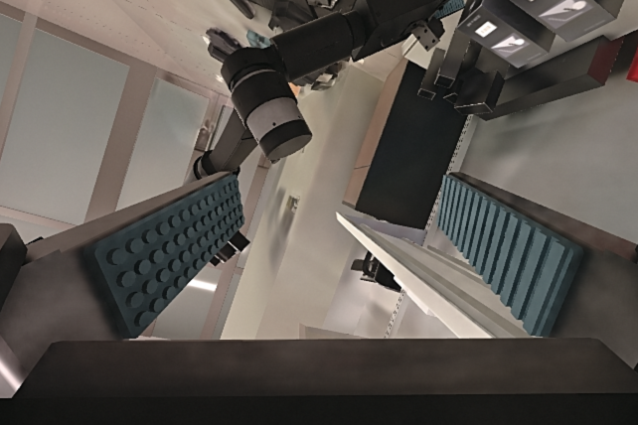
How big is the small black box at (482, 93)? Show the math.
Real size ≈ 10.4 cm
Endpoints: (462, 85), (497, 99)
Size in pixels = √((497 − 462)² + (99 − 85)²) = 38 px
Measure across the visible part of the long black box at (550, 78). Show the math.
Real size ≈ 11.4 cm
Endpoints: (543, 62), (560, 99)
Size in pixels = √((560 − 543)² + (99 − 62)²) = 41 px
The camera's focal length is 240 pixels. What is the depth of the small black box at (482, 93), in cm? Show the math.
Depth = focal length × real size / size in pixels = 240 × 10.4 / 38 = 65.7 cm
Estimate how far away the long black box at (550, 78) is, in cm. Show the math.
Depth = focal length × real size / size in pixels = 240 × 11.4 / 41 = 66.7 cm
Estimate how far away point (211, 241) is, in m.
0.079
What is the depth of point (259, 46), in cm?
140.1
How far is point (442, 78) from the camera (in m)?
0.666
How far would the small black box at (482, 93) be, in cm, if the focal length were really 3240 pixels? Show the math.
Depth = focal length × real size / size in pixels = 3240 × 10.4 / 38 = 886.7 cm
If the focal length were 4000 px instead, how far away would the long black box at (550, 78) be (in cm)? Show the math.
Depth = focal length × real size / size in pixels = 4000 × 11.4 / 41 = 1112.2 cm
